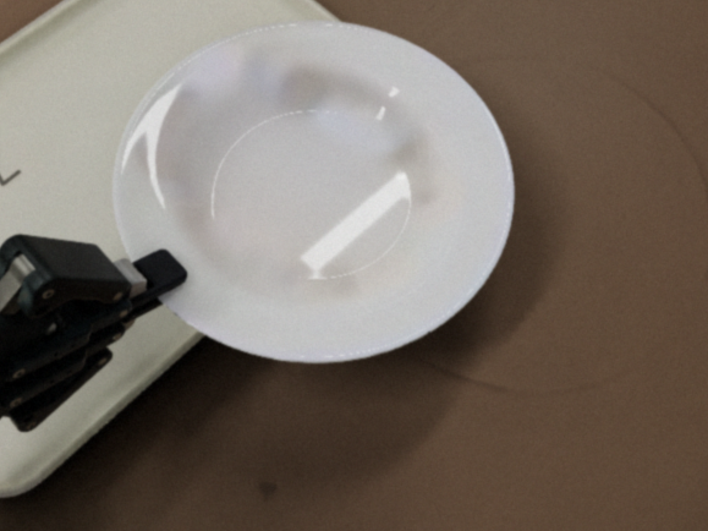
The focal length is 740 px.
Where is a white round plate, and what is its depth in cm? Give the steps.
Pixel: (251, 154)
Edge pixels: (112, 191), (513, 191)
Size in the image = 513 - 112 = 401 px
Real size ~ 22.4 cm
Distance from the camera = focal length * real size / size in the image = 740 * 22.4 / 401 = 41.3 cm
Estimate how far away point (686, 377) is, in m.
0.45
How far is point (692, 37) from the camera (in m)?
0.55
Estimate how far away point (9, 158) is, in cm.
50.6
